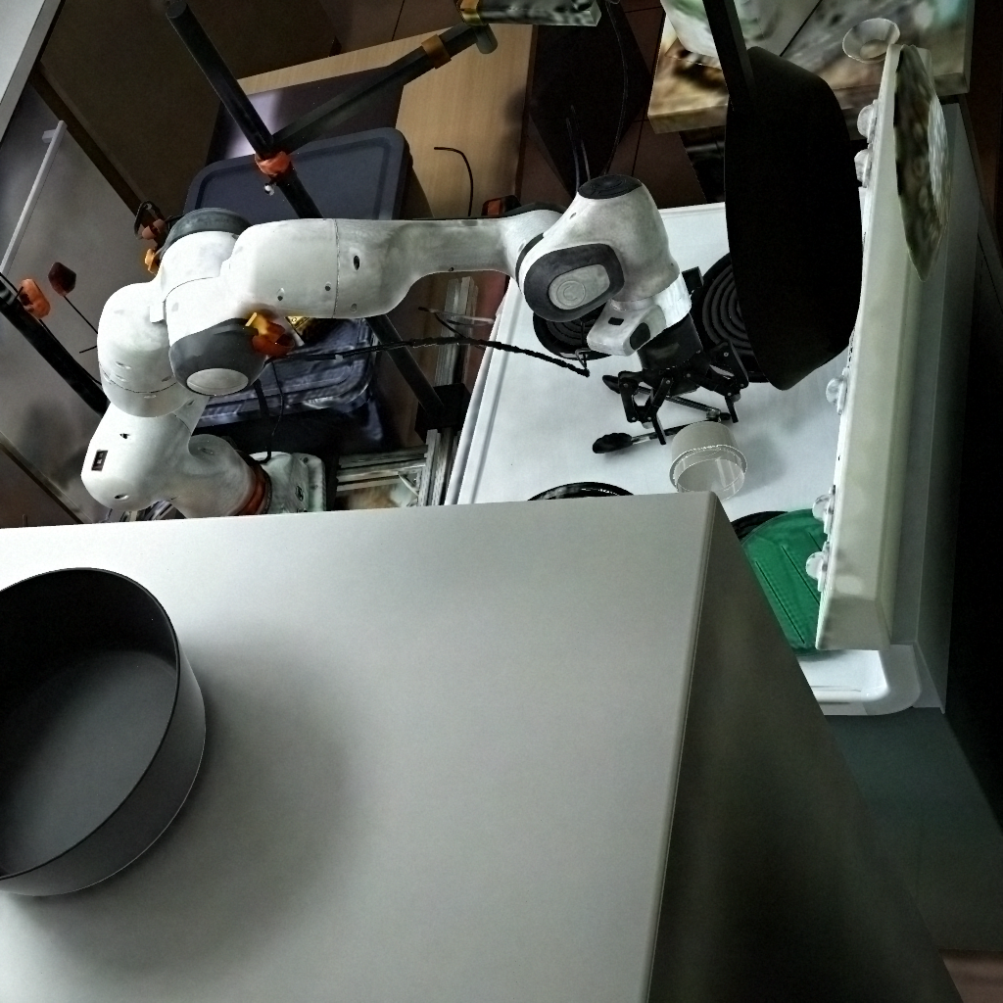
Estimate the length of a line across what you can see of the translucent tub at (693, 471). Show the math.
Physical size ≈ 9.3 cm
Opposite edges: (671, 451), (747, 467)
Apparent size = √((747 − 671)² + (467 − 451)²) = 78 px
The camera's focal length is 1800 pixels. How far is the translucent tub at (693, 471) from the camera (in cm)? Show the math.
Distance from the camera = focal length × physical size ÷ apparent size = 1800 × 9.3 ÷ 78 = 214.6 cm
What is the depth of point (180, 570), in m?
1.419
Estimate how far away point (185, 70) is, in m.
3.727
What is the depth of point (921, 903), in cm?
247.9
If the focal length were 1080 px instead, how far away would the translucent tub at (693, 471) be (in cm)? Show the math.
Distance from the camera = focal length × physical size ÷ apparent size = 1080 × 9.3 ÷ 78 = 128.8 cm
